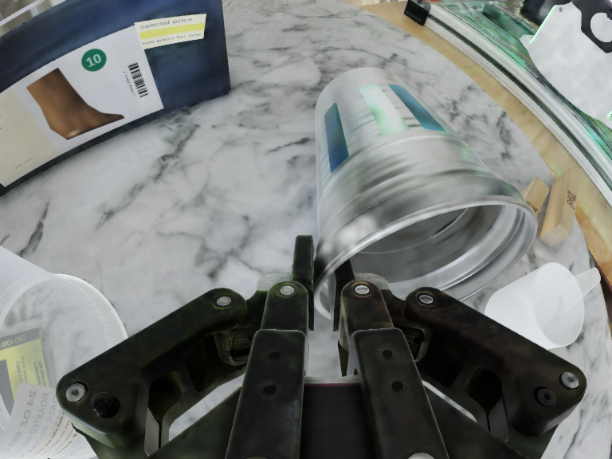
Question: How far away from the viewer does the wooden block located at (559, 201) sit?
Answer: 19.6 cm

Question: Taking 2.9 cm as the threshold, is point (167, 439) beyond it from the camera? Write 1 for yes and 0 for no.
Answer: 1

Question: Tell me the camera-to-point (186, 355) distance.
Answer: 8.3 cm

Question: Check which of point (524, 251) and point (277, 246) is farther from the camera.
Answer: point (277, 246)

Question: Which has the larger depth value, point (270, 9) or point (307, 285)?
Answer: point (270, 9)

